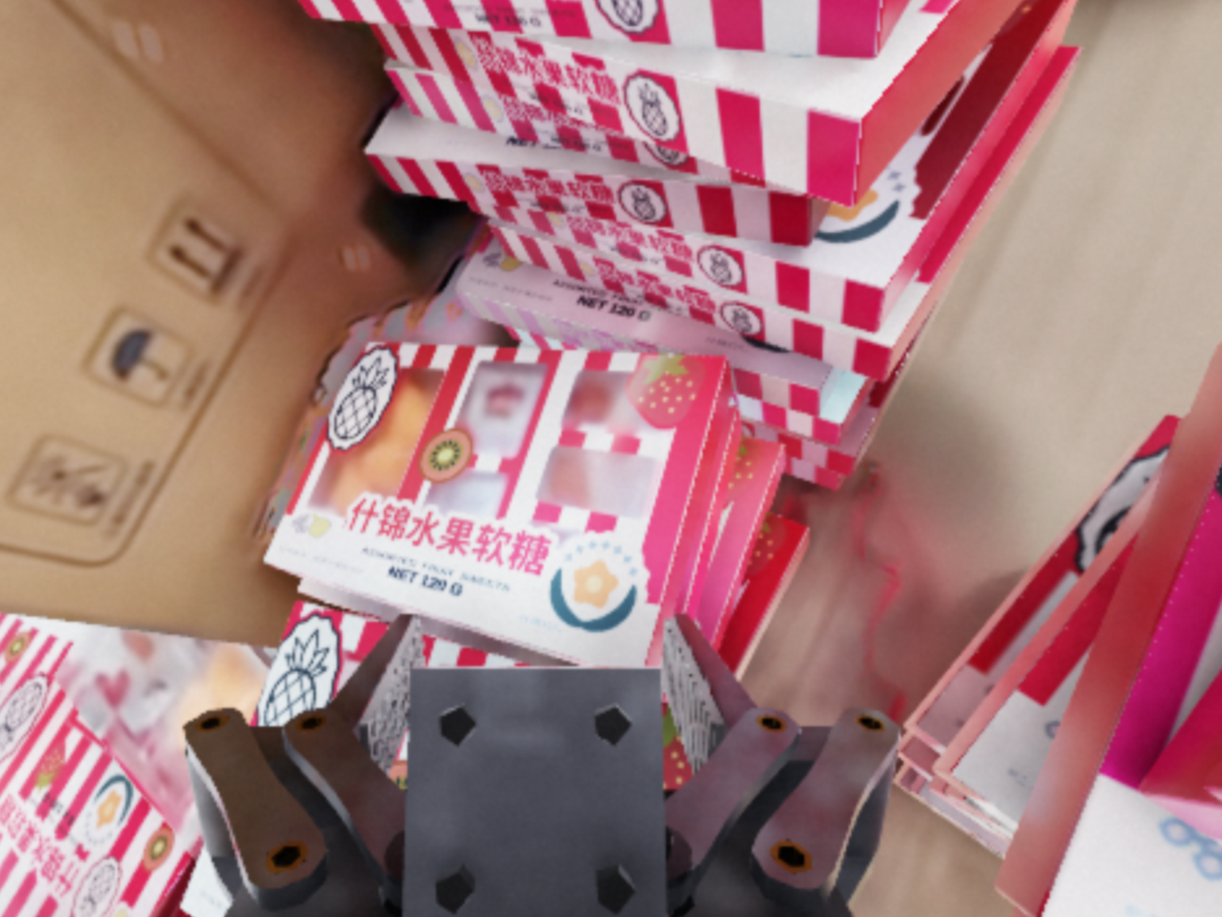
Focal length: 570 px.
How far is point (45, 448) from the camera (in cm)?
22.1
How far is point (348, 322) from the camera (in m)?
0.304
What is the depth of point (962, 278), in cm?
34.6
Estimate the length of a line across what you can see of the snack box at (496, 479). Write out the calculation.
Real size: about 13.3 cm
Opposite edges: (458, 626), (532, 347)
Size in pixels = sqrt((532 - 458)^2 + (626 - 347)^2) = 289 px
